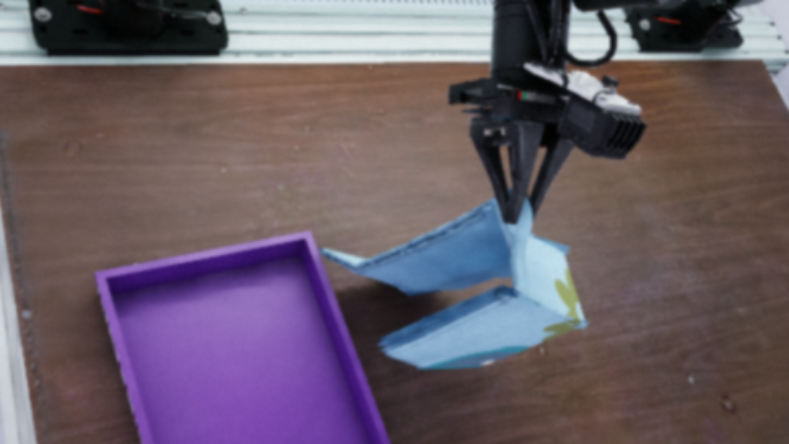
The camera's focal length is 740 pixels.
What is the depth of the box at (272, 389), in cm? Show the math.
Physical span ~ 20.8 cm
Edge pixels: (137, 428), (361, 364)
Span in pixels = sqrt((361 - 137)**2 + (428 - 364)**2) = 233 px
Distance = focal length * physical span / span in pixels = 740 * 20.8 / 233 = 66.1 cm
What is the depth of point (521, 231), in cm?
56.3
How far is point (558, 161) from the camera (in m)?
0.553
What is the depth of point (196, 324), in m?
0.735
